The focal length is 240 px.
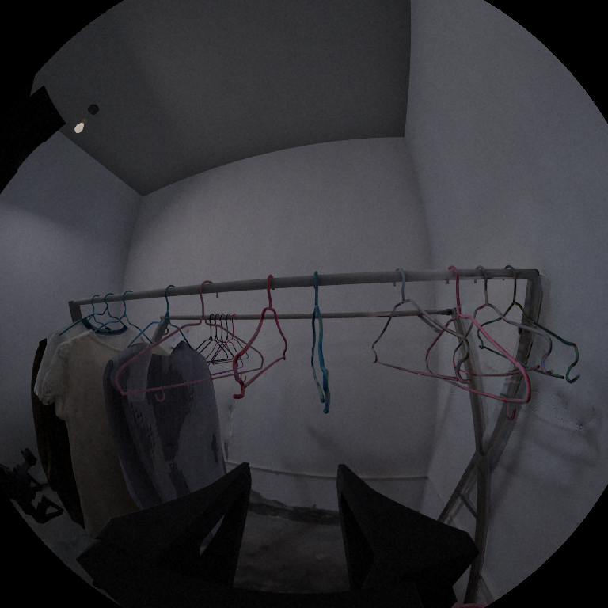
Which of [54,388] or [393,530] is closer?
[393,530]

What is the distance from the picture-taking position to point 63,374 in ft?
1.125

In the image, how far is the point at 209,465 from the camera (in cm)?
52.6

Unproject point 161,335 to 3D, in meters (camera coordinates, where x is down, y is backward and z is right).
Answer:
(0.153, -1.048, -0.696)

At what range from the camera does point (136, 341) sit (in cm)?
65.2

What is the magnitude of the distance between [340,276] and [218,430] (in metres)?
0.524

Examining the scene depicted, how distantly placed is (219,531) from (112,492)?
68.6cm

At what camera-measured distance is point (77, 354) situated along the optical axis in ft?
1.256

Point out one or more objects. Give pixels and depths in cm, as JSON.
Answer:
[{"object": "pinkish red hanger", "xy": [264, 311], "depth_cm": 41.4}, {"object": "pale hanger", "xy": [426, 313], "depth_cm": 31.7}, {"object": "metal clothes rack", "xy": [478, 460], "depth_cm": 49.8}, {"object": "pink hanger", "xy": [491, 341], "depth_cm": 26.6}, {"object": "clothes hanger", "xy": [534, 331], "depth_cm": 22.4}]

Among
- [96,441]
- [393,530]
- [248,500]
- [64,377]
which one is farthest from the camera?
[96,441]

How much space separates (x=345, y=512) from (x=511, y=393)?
0.622 metres

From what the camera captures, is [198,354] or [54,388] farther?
[198,354]

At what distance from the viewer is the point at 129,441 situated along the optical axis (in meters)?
0.297

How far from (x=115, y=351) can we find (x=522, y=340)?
999 mm

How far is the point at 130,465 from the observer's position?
28.4cm

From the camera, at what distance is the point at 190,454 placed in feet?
1.510

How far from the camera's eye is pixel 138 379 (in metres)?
0.353

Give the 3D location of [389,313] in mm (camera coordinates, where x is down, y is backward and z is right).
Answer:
(37, -872, 318)
